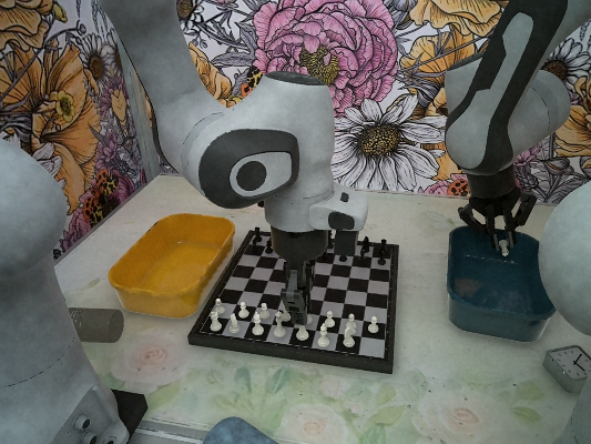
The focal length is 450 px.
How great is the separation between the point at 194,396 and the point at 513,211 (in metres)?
0.81

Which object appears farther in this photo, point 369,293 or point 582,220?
point 369,293

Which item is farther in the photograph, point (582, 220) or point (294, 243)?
point (294, 243)

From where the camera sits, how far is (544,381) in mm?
626

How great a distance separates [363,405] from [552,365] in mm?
277

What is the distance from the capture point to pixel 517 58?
0.48 meters

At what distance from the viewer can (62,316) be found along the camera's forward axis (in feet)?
1.57

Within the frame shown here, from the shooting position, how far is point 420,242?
0.93 meters

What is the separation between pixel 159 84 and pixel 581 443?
20.68 inches

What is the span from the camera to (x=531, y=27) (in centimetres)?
45.4

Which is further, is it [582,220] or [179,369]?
[179,369]

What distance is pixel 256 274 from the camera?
0.83 m

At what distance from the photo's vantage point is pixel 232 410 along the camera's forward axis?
60.5 centimetres

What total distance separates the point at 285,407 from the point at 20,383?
31.2 centimetres

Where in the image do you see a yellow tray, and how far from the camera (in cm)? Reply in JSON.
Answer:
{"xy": [185, 278], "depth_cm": 84.9}

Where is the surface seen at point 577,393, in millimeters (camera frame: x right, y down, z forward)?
(387, 235, 607)

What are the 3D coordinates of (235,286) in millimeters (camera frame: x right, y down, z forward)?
(-105, 115, 800)

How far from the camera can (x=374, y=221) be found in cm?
101.1
